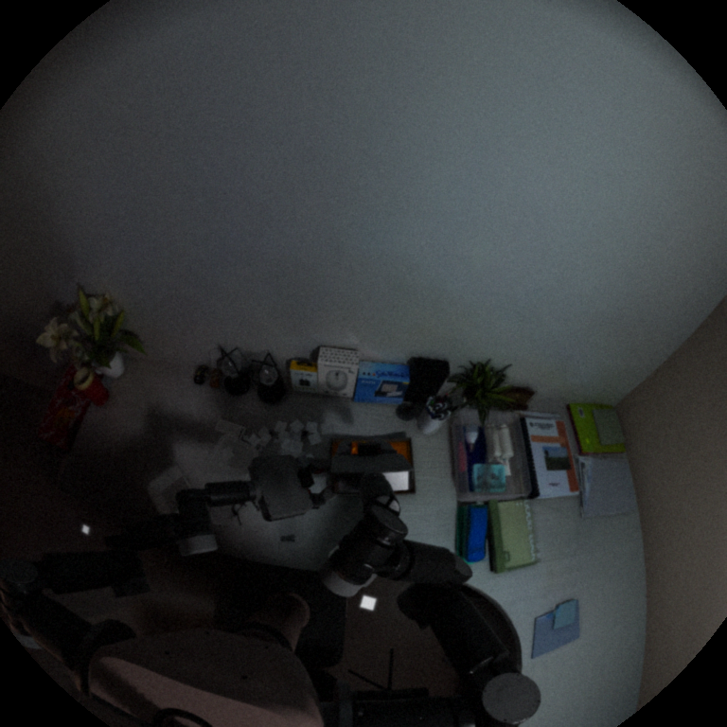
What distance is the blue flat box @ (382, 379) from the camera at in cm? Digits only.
90.8

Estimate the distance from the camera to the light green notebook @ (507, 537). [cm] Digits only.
74.7

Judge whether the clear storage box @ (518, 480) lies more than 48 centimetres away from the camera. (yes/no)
yes

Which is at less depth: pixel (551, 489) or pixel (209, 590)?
pixel (551, 489)

